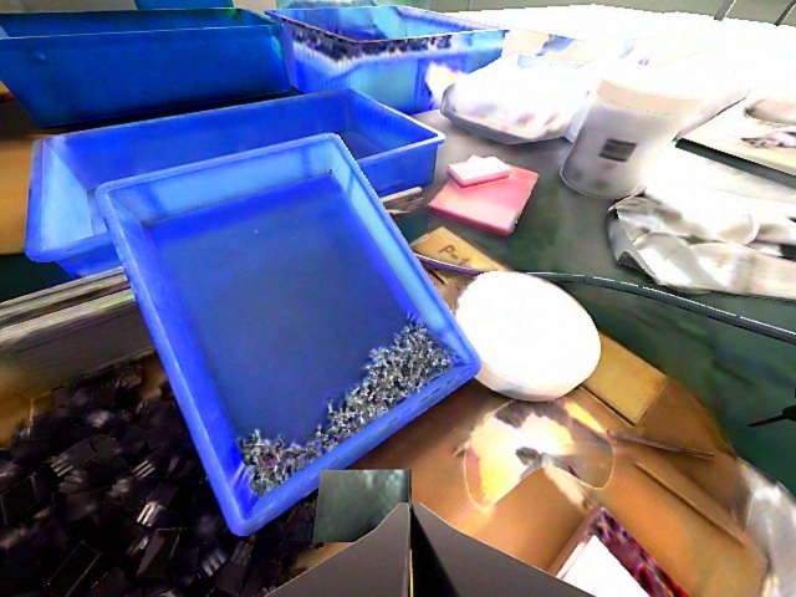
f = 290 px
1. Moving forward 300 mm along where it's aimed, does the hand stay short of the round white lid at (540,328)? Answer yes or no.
no
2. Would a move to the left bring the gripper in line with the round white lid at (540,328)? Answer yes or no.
no
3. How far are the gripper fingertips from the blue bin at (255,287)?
173 mm
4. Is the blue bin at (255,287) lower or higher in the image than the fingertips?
higher
